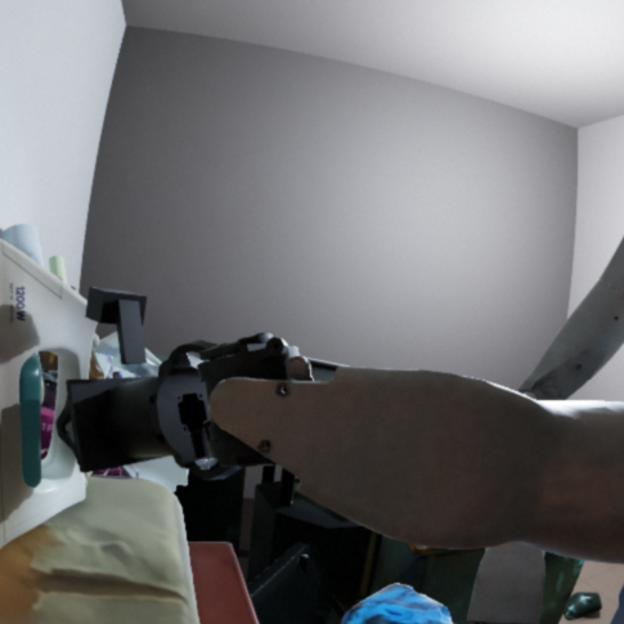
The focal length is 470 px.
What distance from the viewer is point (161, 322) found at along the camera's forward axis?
2284 millimetres

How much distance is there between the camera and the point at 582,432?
0.723ft

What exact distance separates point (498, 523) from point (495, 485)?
2.1cm

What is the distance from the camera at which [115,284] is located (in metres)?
2.20

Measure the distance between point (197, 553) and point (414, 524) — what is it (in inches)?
11.27

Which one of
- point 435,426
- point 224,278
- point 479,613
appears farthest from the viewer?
point 224,278

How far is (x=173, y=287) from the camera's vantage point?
2.27 meters

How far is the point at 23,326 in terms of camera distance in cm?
30.5

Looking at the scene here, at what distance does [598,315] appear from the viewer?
0.71 m

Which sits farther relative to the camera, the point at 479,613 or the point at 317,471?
the point at 479,613

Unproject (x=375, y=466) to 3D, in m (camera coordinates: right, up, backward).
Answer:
(0.030, -0.076, -0.222)

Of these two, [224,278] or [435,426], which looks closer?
[435,426]

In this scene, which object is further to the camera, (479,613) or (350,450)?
(479,613)

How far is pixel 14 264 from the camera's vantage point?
0.988 feet

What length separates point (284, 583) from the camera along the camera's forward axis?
1.06m

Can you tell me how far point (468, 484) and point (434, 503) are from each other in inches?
0.76

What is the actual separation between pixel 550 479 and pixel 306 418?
0.422ft

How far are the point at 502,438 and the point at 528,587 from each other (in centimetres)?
44.6

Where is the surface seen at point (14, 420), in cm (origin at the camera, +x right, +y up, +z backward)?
(-21.2, -8.7, -29.2)

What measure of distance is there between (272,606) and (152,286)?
165.9 cm

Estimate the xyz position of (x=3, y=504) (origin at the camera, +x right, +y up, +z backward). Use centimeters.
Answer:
(-22.4, -15.3, -28.2)

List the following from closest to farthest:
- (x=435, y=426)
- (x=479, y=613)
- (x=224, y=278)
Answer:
1. (x=435, y=426)
2. (x=479, y=613)
3. (x=224, y=278)

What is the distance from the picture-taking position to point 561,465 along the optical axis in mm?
214
